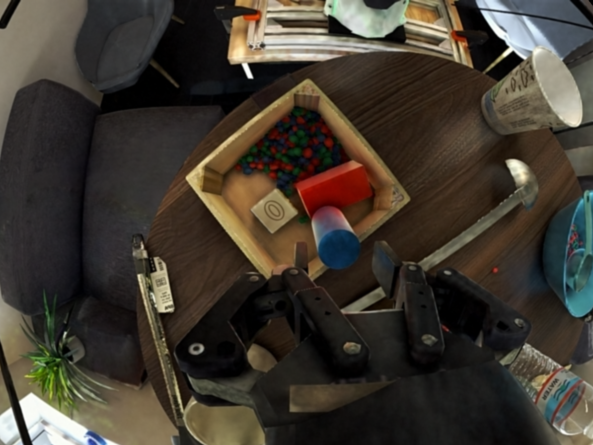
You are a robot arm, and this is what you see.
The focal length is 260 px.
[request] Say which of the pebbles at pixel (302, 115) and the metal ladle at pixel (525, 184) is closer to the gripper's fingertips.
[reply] the pebbles
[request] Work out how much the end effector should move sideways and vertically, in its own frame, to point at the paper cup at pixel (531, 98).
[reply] right by 19.8 cm, then up by 14.2 cm
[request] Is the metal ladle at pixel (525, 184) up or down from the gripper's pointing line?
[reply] up
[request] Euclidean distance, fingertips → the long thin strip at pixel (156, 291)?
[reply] 21.2 cm
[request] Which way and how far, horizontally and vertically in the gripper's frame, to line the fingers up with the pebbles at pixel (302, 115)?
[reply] left by 2.2 cm, then up by 9.5 cm
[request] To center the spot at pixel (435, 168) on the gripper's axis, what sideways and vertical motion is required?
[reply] right by 12.5 cm, then up by 5.1 cm
